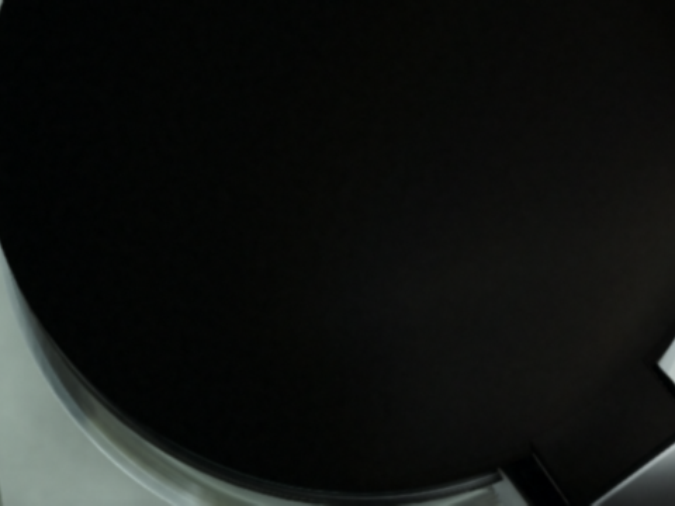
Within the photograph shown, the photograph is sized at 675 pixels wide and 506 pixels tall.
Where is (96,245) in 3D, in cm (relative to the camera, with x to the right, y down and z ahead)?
(-3.5, -0.1, 11.0)

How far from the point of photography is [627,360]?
10.8cm

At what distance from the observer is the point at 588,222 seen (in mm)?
111

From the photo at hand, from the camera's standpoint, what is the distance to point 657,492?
104mm

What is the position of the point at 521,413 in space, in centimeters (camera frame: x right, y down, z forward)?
(2.6, 2.3, 10.6)

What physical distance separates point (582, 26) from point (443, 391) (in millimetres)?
60

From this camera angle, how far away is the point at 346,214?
111 millimetres

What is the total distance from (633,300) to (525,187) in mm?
23

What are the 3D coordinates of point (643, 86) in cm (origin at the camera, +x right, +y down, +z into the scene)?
(4.7, -2.6, 11.5)

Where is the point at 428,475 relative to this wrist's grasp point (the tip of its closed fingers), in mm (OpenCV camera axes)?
(10, 12, 13)

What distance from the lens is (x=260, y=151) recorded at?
112 millimetres

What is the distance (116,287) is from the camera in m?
0.11

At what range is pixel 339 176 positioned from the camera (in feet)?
0.37

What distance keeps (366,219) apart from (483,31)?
0.115ft

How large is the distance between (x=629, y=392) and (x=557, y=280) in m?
0.02

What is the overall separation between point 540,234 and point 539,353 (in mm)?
17

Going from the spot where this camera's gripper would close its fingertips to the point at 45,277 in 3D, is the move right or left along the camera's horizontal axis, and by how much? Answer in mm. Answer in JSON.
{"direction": "left", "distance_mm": 44}

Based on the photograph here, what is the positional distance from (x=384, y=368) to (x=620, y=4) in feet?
0.22

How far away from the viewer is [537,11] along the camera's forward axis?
4.60 inches

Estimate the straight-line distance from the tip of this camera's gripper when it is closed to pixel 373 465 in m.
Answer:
0.02

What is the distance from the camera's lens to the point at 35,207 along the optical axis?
4.39 inches
